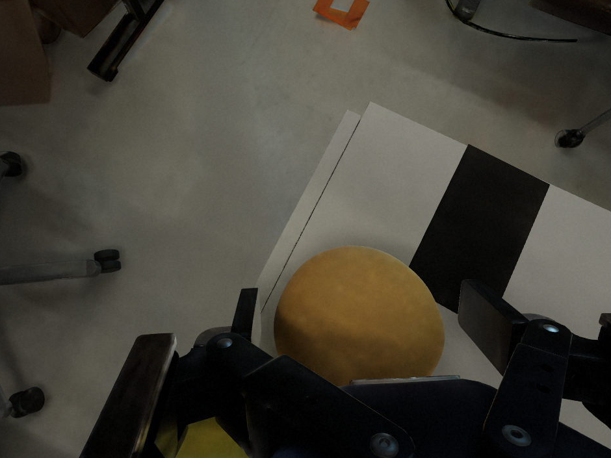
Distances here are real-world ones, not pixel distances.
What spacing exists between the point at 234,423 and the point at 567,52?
1499 mm

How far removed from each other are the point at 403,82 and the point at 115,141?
2.872ft

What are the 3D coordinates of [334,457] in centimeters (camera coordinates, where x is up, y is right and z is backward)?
(-4.5, 0.6, -7.2)

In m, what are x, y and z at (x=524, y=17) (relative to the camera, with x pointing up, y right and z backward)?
(0.679, 0.703, -1.208)

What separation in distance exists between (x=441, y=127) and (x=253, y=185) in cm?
58.5

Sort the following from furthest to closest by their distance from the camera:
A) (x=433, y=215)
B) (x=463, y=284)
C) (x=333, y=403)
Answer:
(x=433, y=215) → (x=463, y=284) → (x=333, y=403)

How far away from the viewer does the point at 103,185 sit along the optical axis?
104.9 cm

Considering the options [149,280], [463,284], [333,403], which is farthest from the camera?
[149,280]

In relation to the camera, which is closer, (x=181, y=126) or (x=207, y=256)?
(x=207, y=256)

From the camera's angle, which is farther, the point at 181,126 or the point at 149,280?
the point at 181,126

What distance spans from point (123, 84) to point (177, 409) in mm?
1234

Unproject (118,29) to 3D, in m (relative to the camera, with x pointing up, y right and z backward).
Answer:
(0.566, -0.530, -1.064)

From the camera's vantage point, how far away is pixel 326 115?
111.4 cm

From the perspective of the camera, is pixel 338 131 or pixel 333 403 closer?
pixel 333 403

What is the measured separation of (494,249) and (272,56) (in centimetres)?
111.9

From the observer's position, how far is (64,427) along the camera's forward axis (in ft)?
2.988

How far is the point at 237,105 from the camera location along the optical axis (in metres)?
1.114

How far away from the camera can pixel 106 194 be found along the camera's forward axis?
1043mm

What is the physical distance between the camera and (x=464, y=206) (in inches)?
7.78

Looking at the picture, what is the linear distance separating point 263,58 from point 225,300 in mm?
736

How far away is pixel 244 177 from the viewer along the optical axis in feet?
3.495

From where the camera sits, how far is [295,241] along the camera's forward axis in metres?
0.189

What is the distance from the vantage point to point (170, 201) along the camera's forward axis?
41.11 inches
